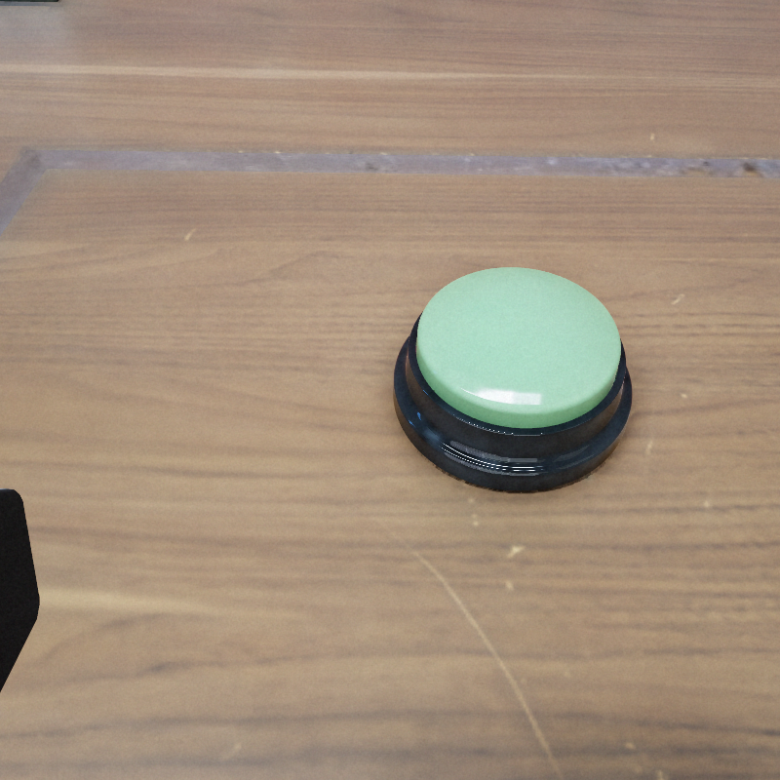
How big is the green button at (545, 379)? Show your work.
Real size ≈ 8.4 cm
Edge pixels: (393, 379), (630, 379)
Size in pixels = 630 − 393 = 237 px
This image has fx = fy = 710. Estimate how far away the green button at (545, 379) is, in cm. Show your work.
Distance from the camera = focal length × real size ÷ size in pixels = 710 × 8.4 ÷ 237 = 25.2 cm
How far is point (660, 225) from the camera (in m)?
0.34
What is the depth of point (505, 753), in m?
0.19
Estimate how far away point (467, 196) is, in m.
0.35
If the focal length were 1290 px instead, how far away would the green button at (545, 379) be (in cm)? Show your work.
Distance from the camera = focal length × real size ÷ size in pixels = 1290 × 8.4 ÷ 237 = 45.7 cm
